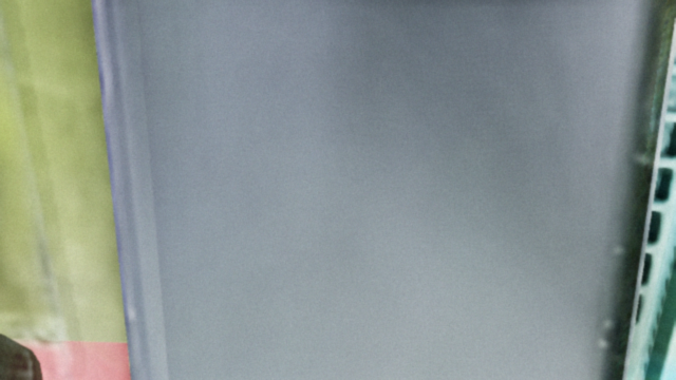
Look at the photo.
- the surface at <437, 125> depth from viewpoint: 3.3 inches
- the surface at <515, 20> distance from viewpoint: 3.1 inches
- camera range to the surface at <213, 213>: 3.4 inches
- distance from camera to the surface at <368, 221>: 3.4 inches
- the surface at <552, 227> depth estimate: 3.4 inches
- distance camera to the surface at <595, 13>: 3.1 inches
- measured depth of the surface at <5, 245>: 3.5 inches
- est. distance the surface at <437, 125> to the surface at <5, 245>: 2.5 inches
